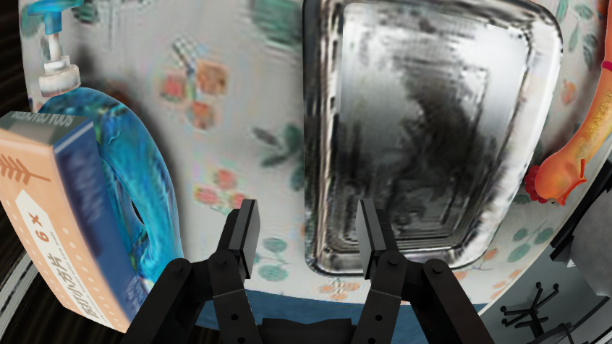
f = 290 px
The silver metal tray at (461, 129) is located 13 centimetres from the end effector's fingertips.
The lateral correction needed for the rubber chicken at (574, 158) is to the right.
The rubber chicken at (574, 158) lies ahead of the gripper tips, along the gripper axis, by 3 centimetres.
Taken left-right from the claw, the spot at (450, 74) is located 10 centimetres to the right.
